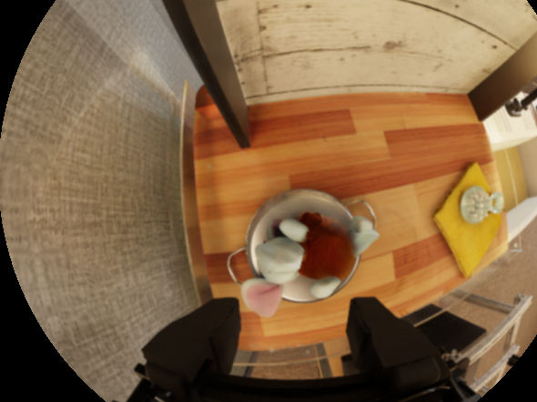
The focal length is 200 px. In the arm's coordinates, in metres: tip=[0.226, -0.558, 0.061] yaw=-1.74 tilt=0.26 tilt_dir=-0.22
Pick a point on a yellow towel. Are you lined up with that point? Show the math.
Yellow towel: at (461, 244)
Going straight down, the gripper lands at: (293, 281)
Gap right in the picture ≈ 0.182 m
Gap up in the picture ≈ 0.006 m
Picture right, in the arm's axes = (cos(yaw), sin(yaw)) = (cos(-1.74), sin(-1.74)) = (-0.168, -0.986)
Picture up, in the arm's axes = (-sin(yaw), cos(yaw)) = (0.986, -0.168)
Move = gap right * picture right + gap up * picture up = 0.182 * (-0.168, -0.986) + 0.006 * (0.986, -0.168) = (-0.025, -0.180) m
Goal = tip + move = (0.226, -0.558) + (-0.025, -0.180) = (0.201, -0.738) m
Length of the move = sqrt((-0.025)^2 + (-0.180)^2) = 0.182 m
Lined up (within 0.02 m)? 0.182 >= 0.02, so no
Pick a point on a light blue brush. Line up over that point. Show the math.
Light blue brush: at (480, 206)
Going straight down, the gripper lands at: (293, 281)
Gap right in the picture ≈ 0.188 m
Gap up in the picture ≈ 0.044 m
Picture right, in the arm's axes = (cos(yaw), sin(yaw)) = (cos(-1.74), sin(-1.74)) = (-0.168, -0.986)
Picture up, in the arm's axes = (-sin(yaw), cos(yaw)) = (0.986, -0.168)
Move = gap right * picture right + gap up * picture up = 0.188 * (-0.168, -0.986) + 0.044 * (0.986, -0.168) = (0.012, -0.193) m
Goal = tip + move = (0.226, -0.558) + (0.012, -0.193) = (0.238, -0.751) m
Length of the move = sqrt(0.012^2 + (-0.193)^2) = 0.193 m
Lined up before the move (within 0.02 m)? 0.193 >= 0.02, so no
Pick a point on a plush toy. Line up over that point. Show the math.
Plush toy: at (312, 243)
Going straight down, the gripper lands at: (293, 281)
Gap right in the picture ≈ 0.010 m
Gap up in the picture ≈ 0.031 m
Picture right, in the arm's axes = (cos(yaw), sin(yaw)) = (cos(-1.74), sin(-1.74)) = (-0.168, -0.986)
Picture up, in the arm's axes = (-sin(yaw), cos(yaw)) = (0.986, -0.168)
Move = gap right * picture right + gap up * picture up = 0.010 * (-0.168, -0.986) + 0.031 * (0.986, -0.168) = (0.029, -0.015) m
Goal = tip + move = (0.226, -0.558) + (0.029, -0.015) = (0.255, -0.573) m
Length of the move = sqrt(0.029^2 + (-0.015)^2) = 0.033 m
Lined up before the move (within 0.02 m)? 0.033 >= 0.02, so no
